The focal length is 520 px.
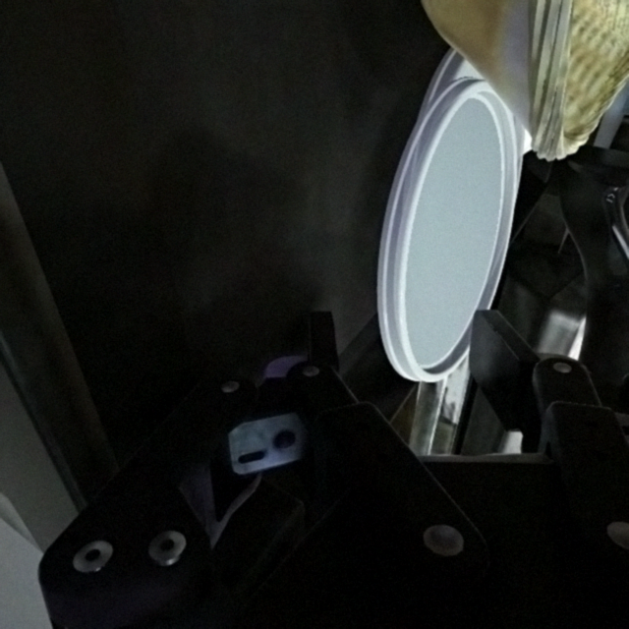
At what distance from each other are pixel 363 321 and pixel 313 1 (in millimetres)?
122

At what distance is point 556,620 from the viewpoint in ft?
0.218

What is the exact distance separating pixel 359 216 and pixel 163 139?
92 millimetres

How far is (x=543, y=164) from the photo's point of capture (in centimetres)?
38.3

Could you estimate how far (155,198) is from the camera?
96 millimetres

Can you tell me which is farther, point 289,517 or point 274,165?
point 289,517

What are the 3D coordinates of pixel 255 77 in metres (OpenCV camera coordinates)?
(-0.012, -0.049, 0.108)

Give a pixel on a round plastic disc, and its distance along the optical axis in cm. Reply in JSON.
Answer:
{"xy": [458, 257], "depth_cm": 22.0}

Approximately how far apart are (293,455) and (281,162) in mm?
70

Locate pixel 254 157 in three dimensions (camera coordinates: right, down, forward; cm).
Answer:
(-1.4, -3.5, 11.7)

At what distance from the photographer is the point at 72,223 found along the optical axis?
0.083m

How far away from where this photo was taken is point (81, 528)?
0.078 metres

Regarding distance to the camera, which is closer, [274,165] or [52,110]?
[52,110]

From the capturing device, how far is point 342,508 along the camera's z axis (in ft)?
0.278

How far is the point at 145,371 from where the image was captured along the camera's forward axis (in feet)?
0.359

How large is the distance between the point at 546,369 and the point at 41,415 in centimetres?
10.6

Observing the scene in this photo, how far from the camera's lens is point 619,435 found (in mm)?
92

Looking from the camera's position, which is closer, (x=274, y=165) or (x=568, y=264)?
(x=274, y=165)
